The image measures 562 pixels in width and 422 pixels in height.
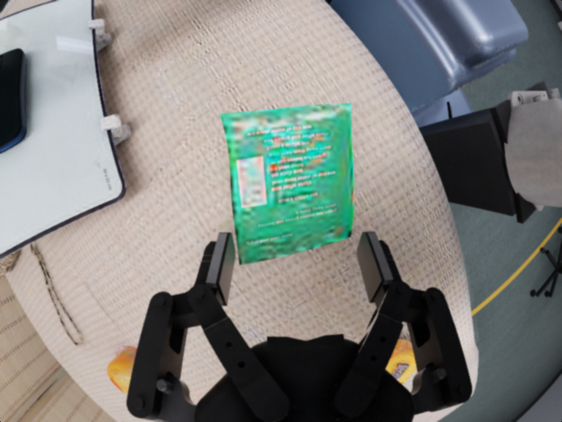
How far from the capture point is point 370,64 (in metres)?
0.206

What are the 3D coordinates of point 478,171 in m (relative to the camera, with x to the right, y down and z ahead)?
(0.302, -0.061, 0.281)

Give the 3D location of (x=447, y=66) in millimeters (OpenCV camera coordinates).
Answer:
(250, -217, 256)

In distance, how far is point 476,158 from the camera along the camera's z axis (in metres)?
0.273

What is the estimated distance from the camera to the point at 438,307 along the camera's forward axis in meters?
0.090

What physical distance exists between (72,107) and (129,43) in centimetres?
10.8

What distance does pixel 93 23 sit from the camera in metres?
0.150

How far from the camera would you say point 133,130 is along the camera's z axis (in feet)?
0.701

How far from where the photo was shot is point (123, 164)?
0.219 m

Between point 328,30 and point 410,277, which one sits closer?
point 328,30

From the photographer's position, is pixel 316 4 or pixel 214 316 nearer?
pixel 214 316

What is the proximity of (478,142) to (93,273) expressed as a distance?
0.553 meters

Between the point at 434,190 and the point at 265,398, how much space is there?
0.252 metres

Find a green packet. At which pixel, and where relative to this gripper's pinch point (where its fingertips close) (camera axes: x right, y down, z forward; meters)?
(271, 163), offset (-0.015, -0.044, -0.008)

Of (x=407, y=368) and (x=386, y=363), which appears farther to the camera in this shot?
(x=407, y=368)

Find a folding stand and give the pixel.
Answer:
(123, 131)

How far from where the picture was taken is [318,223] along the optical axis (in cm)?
15.5

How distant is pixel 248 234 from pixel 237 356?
0.082 metres

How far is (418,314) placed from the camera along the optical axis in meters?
0.098
